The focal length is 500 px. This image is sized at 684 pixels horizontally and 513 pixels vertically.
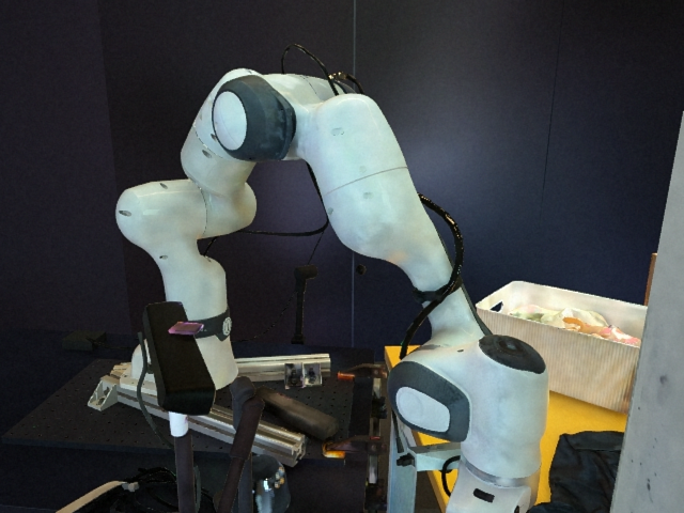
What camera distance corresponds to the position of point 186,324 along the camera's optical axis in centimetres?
44.7

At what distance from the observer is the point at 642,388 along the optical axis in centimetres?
34.9

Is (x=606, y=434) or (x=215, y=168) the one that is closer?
(x=215, y=168)

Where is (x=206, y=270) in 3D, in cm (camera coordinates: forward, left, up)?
(88.4, 24.1, -2.6)

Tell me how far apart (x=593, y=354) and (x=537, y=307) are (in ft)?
1.00

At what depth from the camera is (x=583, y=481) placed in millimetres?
850

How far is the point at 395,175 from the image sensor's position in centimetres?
56.2

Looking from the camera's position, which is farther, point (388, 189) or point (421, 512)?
point (421, 512)

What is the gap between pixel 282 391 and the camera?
1.04m

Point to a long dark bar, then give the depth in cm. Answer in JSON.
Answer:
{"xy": [305, 414], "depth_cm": 91.2}

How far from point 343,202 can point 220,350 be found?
50.1 cm

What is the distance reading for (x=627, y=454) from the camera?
36.5cm

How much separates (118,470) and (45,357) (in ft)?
1.73

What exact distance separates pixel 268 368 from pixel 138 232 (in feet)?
1.39

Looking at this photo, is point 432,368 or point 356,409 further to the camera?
point 356,409

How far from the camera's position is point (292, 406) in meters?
0.94

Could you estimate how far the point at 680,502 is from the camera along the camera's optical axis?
0.32 meters

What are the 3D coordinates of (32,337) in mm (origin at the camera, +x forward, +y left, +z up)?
(1304, 814, -212)
